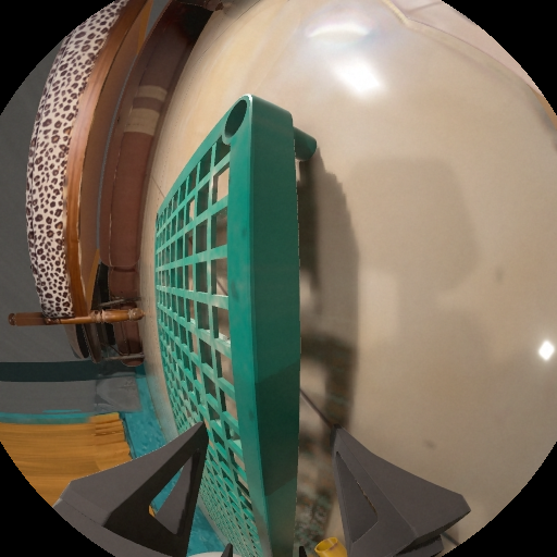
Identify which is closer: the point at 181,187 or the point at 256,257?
the point at 256,257

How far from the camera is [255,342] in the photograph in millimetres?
70

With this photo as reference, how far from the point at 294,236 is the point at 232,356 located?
2.00 inches

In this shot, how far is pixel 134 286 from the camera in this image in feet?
3.189

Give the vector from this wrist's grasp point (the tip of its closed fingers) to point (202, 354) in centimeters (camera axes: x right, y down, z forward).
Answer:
(-3.6, -3.7, 1.9)

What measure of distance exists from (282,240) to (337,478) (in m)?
0.108

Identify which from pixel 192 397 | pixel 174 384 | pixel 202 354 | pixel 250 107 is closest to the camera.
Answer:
pixel 250 107

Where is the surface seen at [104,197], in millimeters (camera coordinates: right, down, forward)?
(-757, -354, 717)

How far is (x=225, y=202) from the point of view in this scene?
0.271 ft

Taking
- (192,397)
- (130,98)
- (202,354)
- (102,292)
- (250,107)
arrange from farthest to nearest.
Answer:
(102,292), (130,98), (192,397), (202,354), (250,107)

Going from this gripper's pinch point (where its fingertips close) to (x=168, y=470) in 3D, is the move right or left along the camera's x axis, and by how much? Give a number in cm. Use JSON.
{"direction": "left", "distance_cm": 3.3}

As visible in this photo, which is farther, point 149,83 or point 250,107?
point 149,83

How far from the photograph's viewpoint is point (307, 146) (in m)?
0.097

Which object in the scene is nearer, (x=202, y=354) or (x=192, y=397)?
(x=202, y=354)

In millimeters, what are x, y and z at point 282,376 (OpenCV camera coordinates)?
(1, 36, 77)

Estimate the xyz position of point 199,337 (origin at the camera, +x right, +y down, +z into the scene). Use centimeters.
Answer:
(-4.2, 3.2, 11.1)

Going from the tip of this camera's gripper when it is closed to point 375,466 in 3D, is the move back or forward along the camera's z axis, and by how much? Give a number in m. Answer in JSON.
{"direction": "back", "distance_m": 0.043}

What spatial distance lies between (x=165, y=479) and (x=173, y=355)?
139mm

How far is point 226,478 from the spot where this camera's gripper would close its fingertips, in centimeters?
7.9

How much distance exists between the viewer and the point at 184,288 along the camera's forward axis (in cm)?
13.0

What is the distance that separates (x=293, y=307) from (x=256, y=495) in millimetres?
104

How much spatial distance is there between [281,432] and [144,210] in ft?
3.601

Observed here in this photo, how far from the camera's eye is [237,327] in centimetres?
7.6

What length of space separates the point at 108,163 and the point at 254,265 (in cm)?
104.3

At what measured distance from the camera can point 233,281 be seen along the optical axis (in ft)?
0.253

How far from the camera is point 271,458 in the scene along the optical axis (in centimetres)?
7.3

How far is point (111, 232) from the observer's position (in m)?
0.798
